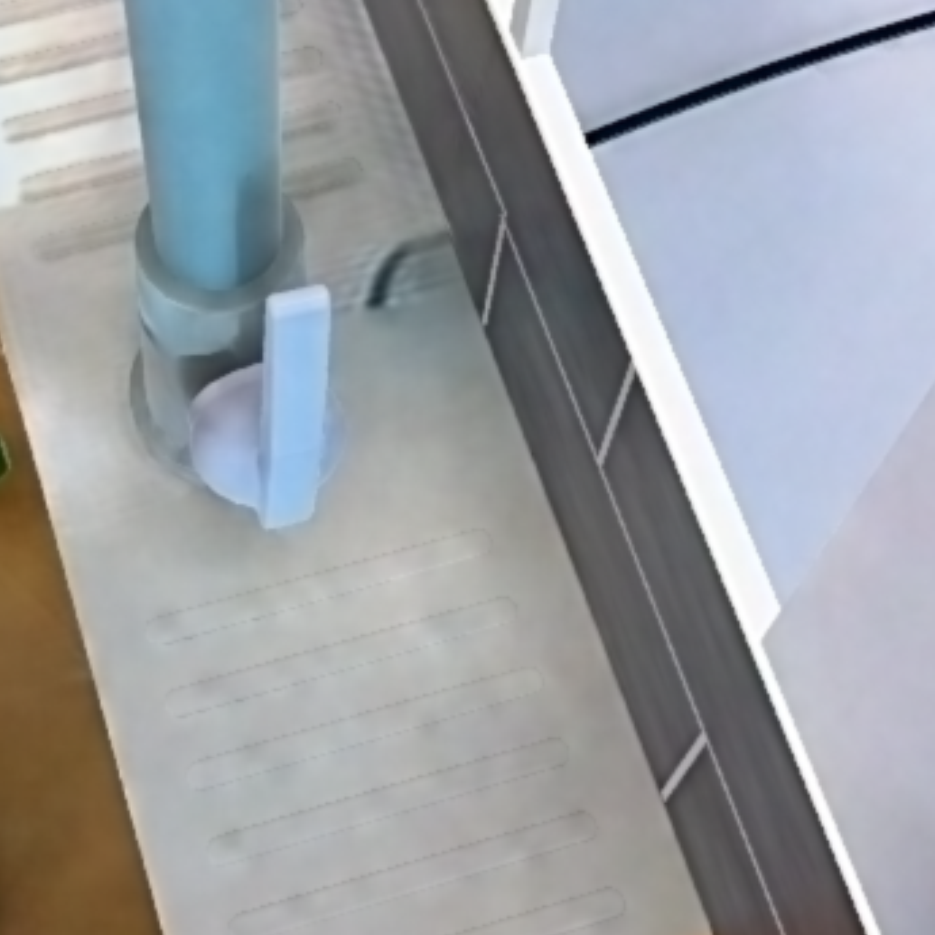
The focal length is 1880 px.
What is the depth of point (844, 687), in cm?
30.2
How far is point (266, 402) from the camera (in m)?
0.362
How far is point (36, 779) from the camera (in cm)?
52.2
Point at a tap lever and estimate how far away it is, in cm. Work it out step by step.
Pixel: (250, 416)
Endpoints: (187, 420), (338, 400)
Size in the image = sqrt((338 - 187)**2 + (420 - 400)**2) = 152 px
Real size ~ 3.3 cm
Depth = focal length * real size / size in the image = 1880 * 3.3 / 152 = 40.8 cm
